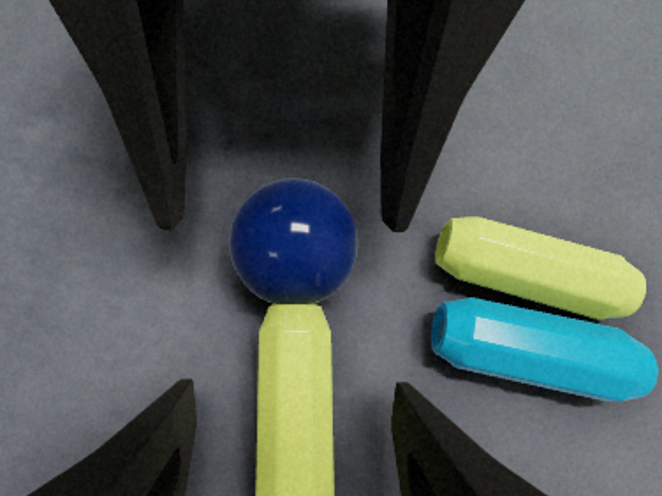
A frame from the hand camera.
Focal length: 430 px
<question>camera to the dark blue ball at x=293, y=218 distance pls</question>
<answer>101 mm</answer>
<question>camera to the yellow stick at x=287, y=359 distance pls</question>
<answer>103 mm</answer>
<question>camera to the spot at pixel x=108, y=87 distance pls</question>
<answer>77 mm</answer>
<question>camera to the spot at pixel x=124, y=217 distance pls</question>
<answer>133 mm</answer>
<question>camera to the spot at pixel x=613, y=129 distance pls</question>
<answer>157 mm</answer>
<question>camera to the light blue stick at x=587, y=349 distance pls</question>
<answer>113 mm</answer>
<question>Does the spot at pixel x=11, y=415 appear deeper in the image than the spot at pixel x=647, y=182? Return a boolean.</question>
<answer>false</answer>
